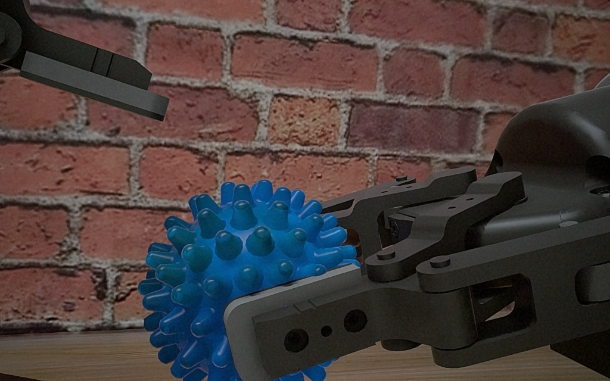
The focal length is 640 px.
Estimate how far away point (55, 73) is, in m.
0.163
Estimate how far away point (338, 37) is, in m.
0.768
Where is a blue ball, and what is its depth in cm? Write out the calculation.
Pixel: (184, 278)
Opposite edges: (153, 347), (311, 199)
Span in pixels = √((311 - 153)² + (347 - 199)²) = 216 px
Actual span ≈ 6.2 cm
Depth = focal length · actual span / span in pixels = 640 · 6.2 / 216 = 18.4 cm
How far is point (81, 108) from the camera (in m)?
0.690
